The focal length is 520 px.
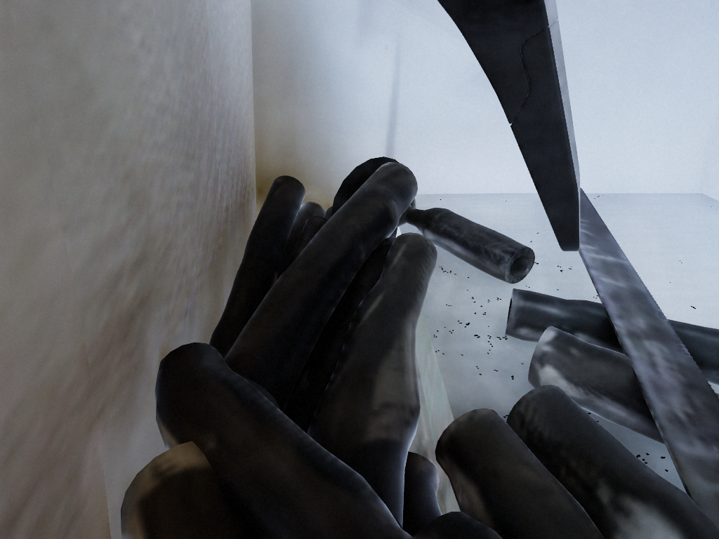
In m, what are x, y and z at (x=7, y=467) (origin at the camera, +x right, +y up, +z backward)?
(-0.031, -0.017, -0.045)

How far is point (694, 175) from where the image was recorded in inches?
8.53

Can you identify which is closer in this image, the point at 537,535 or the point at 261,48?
the point at 537,535

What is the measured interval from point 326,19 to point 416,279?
0.117m

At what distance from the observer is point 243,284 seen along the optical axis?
0.469 feet

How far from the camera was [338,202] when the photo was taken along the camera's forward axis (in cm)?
17.1

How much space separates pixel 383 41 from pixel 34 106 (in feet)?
0.544

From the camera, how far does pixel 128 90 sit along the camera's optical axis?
71 mm

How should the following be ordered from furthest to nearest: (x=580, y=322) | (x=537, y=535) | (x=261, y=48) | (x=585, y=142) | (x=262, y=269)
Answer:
(x=585, y=142)
(x=261, y=48)
(x=262, y=269)
(x=580, y=322)
(x=537, y=535)

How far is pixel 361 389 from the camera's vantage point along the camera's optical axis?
93 millimetres

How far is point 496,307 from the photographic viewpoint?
5.24 inches

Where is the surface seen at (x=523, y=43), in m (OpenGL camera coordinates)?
(0.031, 0.043, -0.099)

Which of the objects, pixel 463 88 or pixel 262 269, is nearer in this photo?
pixel 262 269

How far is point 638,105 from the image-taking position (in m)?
0.207

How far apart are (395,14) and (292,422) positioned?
0.165m

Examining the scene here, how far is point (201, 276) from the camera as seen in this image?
12.3 cm

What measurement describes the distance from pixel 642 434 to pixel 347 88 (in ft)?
0.505
